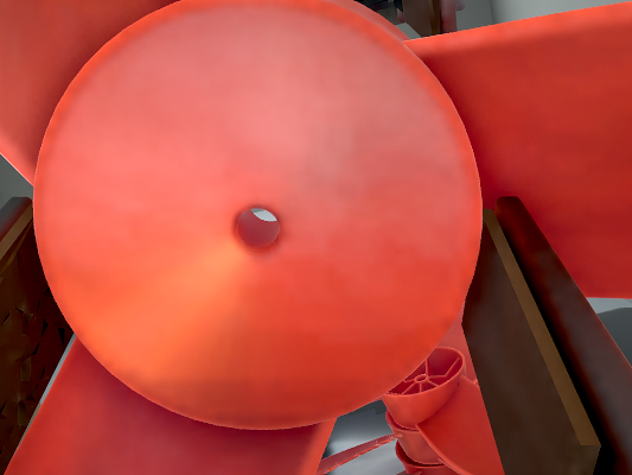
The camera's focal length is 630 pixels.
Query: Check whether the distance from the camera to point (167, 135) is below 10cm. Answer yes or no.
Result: Yes
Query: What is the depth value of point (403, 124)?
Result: 8.6cm
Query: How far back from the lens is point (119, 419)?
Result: 11.7cm
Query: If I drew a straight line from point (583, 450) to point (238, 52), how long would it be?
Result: 6.2cm
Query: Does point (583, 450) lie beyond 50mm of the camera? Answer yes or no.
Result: Yes
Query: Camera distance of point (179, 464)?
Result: 11.2cm
